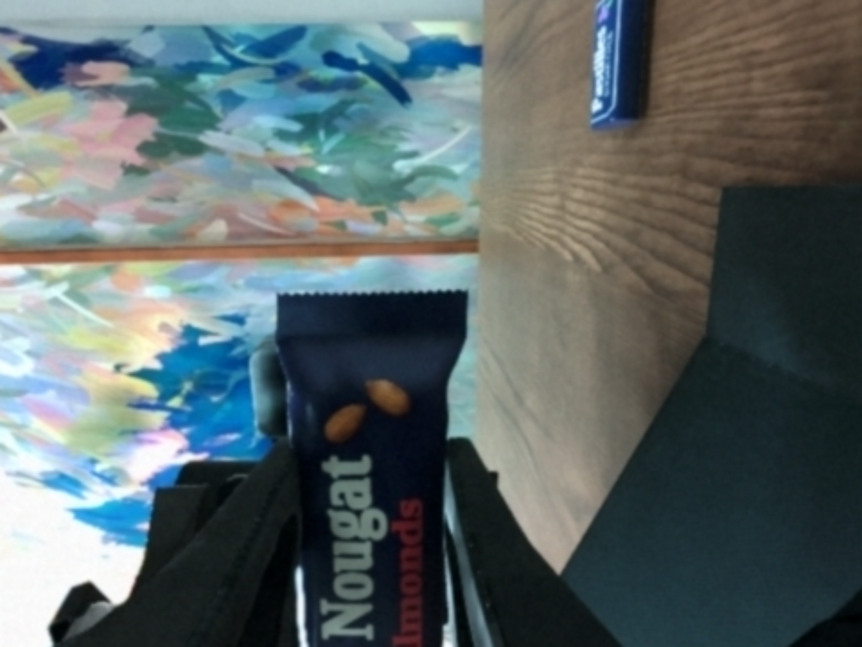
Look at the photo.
How far does the arm still need to advance before the fingertips are even with the small blue candy pack at x=615, y=33? Reply in plain English. 284 mm or so.
My fingers vs the small blue candy pack at x=615, y=33: how far apart, left to right? Reply in plain English. Approximately 135 mm to the right.
